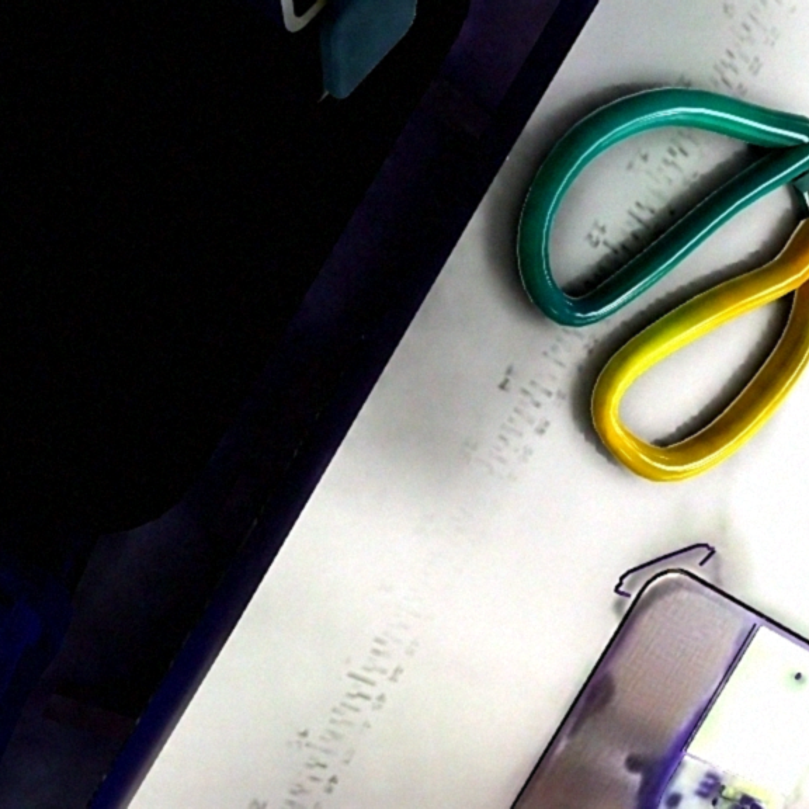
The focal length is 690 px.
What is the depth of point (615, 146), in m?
0.205
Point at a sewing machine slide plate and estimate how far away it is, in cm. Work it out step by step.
Location: (773, 719)
Edges: (736, 773), (808, 651)
Size in the image = sqrt((808 - 736)**2 + (773 - 651)**2) = 142 px
Real size ~ 5.6 cm
Depth = focal length * real size / size in the image = 690 * 5.6 / 142 = 27.2 cm
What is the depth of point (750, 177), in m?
0.211
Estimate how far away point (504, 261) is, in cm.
20.2
